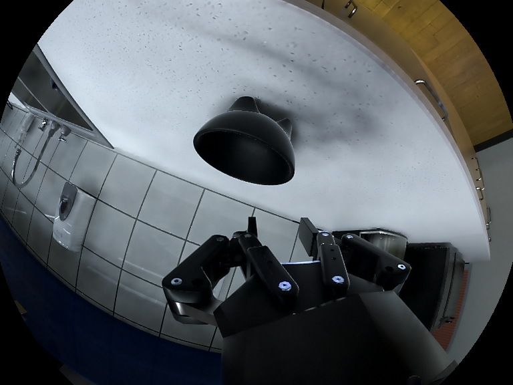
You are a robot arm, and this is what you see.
<question>What's the lateral misalignment of pixel (138, 82) relative to the jaws? Answer in cm. Round it.</question>
<answer>left by 19 cm</answer>
<question>In the photo, does the black bowl at (239, 148) appear to the left of the hand? Write 1 for yes and 0 for no.</question>
<answer>1</answer>
<question>What's the camera's distance to pixel (409, 197)? Answer in cm. Round it.</question>
<answer>26 cm</answer>
<question>how much to nudge the hand left or right for pixel (409, 197)
Answer in cm. Round it.</question>
<answer>right by 26 cm</answer>
